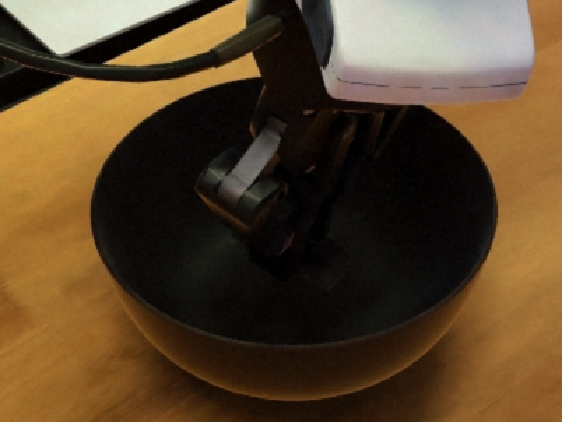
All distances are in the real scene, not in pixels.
How far would I have to move to get from the spot at pixel [140, 376] to the spot at pixel [182, 23] in a straight line? Answer in a sentence.
=> The 3D distance between the spot at pixel [140, 376] and the spot at pixel [182, 23] comes to 0.336 metres.
How far would I have to move to get from the spot at pixel [104, 394] to the spot at pixel [301, 123] in a straight line? Answer in a sentence.
=> The 3D distance between the spot at pixel [104, 394] and the spot at pixel [301, 123] comes to 0.167 metres.
How far would I have to move to get from the spot at pixel [428, 48] to the spot at pixel [243, 217] in a straight line? Answer in a sentence.
=> The 3D distance between the spot at pixel [428, 48] and the spot at pixel [243, 217] comes to 0.123 metres.
From the camera, how far is the spot at pixel [428, 48]? Answer in a sentence.
=> Judging by eye, the spot at pixel [428, 48] is 0.434 metres from the camera.
How far into the scene is the spot at pixel [301, 123], counting from the camera? Answer in a sentence.
=> The z-distance from the camera to the spot at pixel [301, 123] is 0.526 metres.
Can you tell how far the spot at pixel [243, 217] is from the camera? Answer in a sentence.
=> From the lens, the spot at pixel [243, 217] is about 0.530 metres away.
